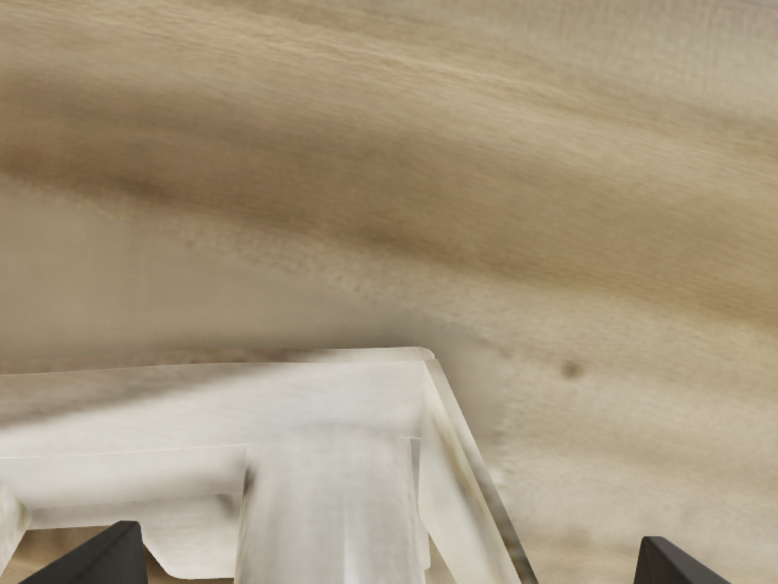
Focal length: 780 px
Along the approach vector, what's the offset from the TCP to the point at [85, 47]? Use a full sentence.
The axial distance from the jaws to the point at [85, 47] is 23 millimeters.
In this image, is the point at [776, 256] less than 37 millimeters from the tips of the fingers? True or false?
False.
To grab the point at [85, 47], do I steer left or right? Use a full sentence.
Horizontally, the point at [85, 47] is offset from the gripper to the left.
